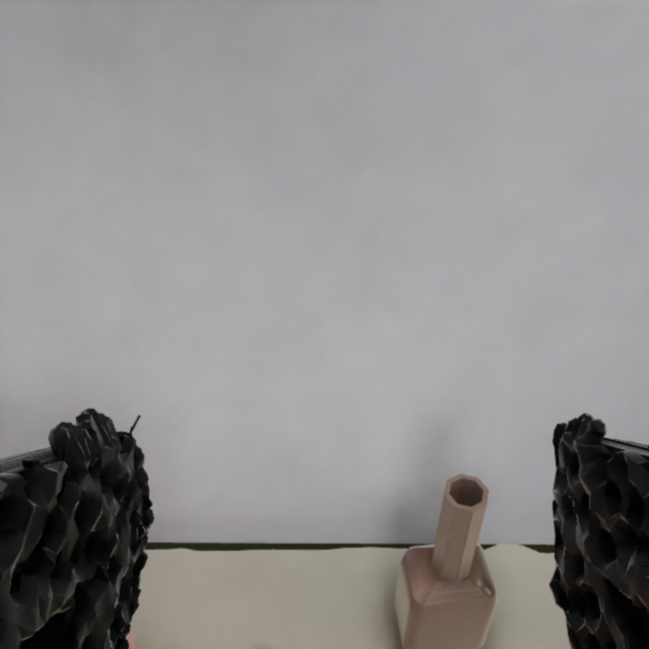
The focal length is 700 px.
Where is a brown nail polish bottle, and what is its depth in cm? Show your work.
Location: (442, 598)
Edges: (400, 561), (486, 561)
Size in pixels = 486 - 400 = 86 px
Physical size ≈ 2.7 cm
Depth = focal length · physical size / size in pixels = 700 · 2.7 / 86 = 22.0 cm
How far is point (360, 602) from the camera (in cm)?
25.0
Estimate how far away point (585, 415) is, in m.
0.073
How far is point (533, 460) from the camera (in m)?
0.236
